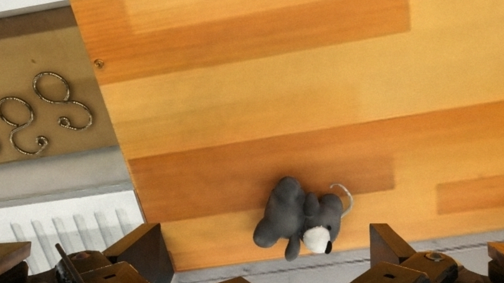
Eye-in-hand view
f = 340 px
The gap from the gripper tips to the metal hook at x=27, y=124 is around 332mm.
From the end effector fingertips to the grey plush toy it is 102mm.
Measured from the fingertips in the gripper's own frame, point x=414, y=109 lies 103mm right, 62mm up and 90mm forward.
